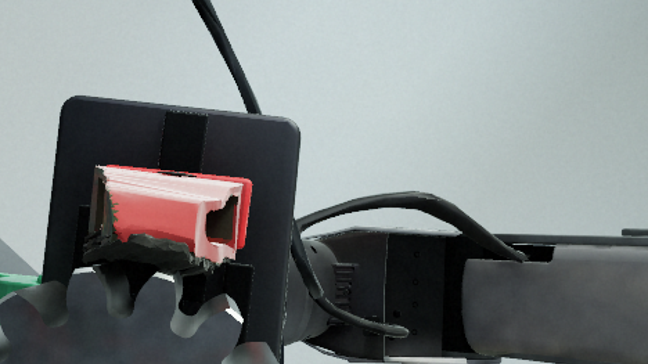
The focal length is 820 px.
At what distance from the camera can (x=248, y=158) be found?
17.3 cm

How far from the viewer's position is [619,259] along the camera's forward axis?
1.587 feet

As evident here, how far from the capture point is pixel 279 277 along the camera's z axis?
0.17 m

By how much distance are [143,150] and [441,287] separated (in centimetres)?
38.6

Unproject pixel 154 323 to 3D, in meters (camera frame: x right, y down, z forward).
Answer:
(-0.018, 0.015, 0.086)

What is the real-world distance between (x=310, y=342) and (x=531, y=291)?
0.436 ft

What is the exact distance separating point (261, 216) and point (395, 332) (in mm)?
312

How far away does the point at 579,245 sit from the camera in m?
0.50

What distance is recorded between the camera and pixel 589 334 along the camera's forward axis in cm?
48.8

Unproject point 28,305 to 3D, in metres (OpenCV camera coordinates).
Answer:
(-0.031, 0.013, 0.084)

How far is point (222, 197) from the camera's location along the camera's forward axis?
0.395 feet

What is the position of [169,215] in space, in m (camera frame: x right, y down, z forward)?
(-0.018, 0.004, 0.094)

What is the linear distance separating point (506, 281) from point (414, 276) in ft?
0.18

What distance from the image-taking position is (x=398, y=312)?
522 mm

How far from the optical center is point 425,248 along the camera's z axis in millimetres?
531

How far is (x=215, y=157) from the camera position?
0.17m

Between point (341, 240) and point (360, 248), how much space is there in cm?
1.4

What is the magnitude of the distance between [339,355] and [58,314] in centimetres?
42.8
